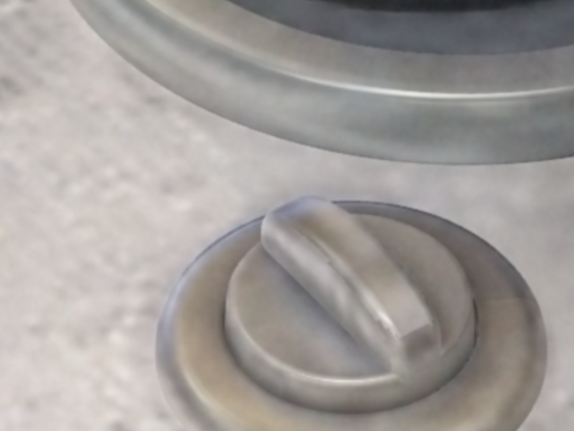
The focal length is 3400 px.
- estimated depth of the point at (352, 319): 46.1 cm
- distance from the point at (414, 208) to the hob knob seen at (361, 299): 4.4 cm
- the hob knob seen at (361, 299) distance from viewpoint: 45.8 cm
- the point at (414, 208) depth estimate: 49.9 cm
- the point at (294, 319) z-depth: 46.7 cm
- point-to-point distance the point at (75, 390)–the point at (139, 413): 1.0 cm
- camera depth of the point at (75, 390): 47.3 cm
